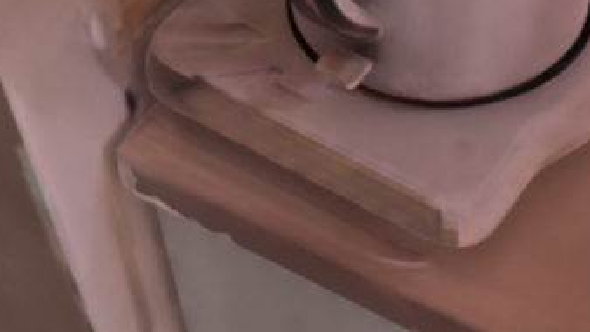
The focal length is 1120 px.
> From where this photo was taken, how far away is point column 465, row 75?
55.7 cm.
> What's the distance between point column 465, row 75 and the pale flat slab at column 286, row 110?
9.3 cm.
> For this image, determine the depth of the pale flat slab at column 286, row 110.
58.0 cm.
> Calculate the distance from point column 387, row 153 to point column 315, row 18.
9.5 cm.
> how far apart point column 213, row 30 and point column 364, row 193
13.2 cm.
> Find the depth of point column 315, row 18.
49.3 cm.
